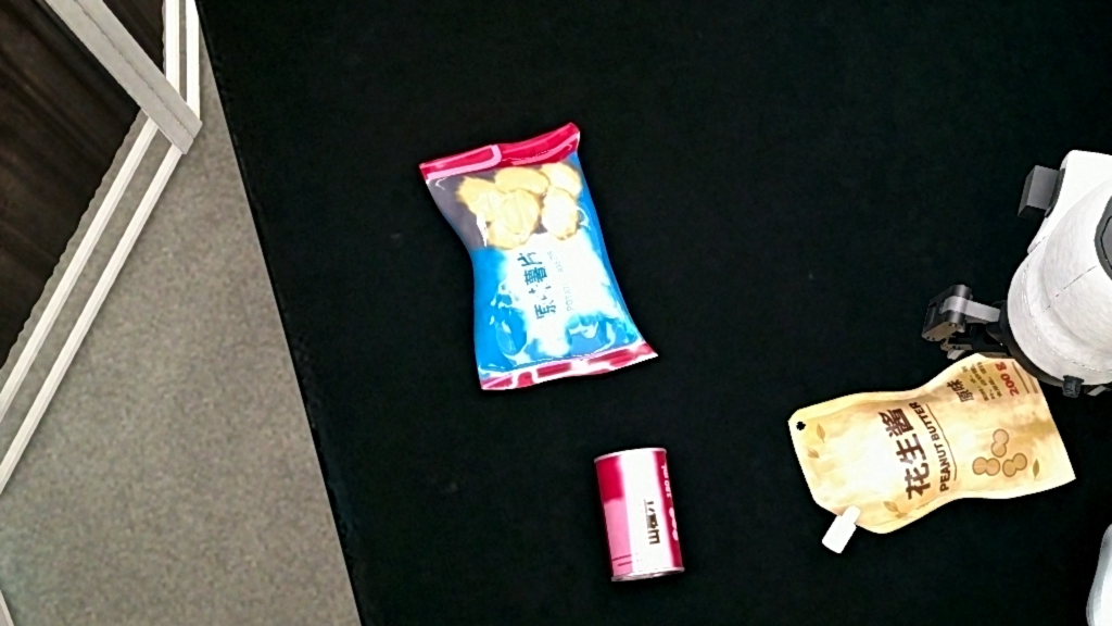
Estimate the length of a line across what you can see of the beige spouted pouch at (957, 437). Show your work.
Physical size ≈ 18.6 cm
Edge pixels: (809, 485), (1048, 409)
Size in the image = √((1048 - 809)² + (485 - 409)²) = 251 px
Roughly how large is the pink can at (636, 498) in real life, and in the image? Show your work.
Physical size ≈ 9.8 cm
Edge pixels: (629, 449), (648, 577)
Size in the image = √((648 - 629)² + (577 - 449)²) = 129 px
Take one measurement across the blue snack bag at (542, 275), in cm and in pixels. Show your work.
Physical size ≈ 19.0 cm
Edge pixels: (505, 143), (570, 375)
Size in the image = √((570 - 505)² + (375 - 143)²) = 241 px
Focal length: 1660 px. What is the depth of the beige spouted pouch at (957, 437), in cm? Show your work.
Depth = focal length · physical size / size in the image = 1660 · 18.6 / 251 = 123.0 cm
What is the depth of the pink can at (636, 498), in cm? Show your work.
Depth = focal length · physical size / size in the image = 1660 · 9.8 / 129 = 126.1 cm
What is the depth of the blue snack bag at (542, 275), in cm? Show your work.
Depth = focal length · physical size / size in the image = 1660 · 19.0 / 241 = 130.9 cm
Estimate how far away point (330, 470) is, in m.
1.256
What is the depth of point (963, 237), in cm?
126.5
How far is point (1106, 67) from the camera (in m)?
1.288
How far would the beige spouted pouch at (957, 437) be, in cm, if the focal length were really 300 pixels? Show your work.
Depth = focal length · physical size / size in the image = 300 · 18.6 / 251 = 22.2 cm
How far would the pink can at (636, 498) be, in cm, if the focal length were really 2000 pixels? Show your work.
Depth = focal length · physical size / size in the image = 2000 · 9.8 / 129 = 151.9 cm
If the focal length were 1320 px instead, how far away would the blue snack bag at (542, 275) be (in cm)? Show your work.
Depth = focal length · physical size / size in the image = 1320 · 19.0 / 241 = 104.1 cm
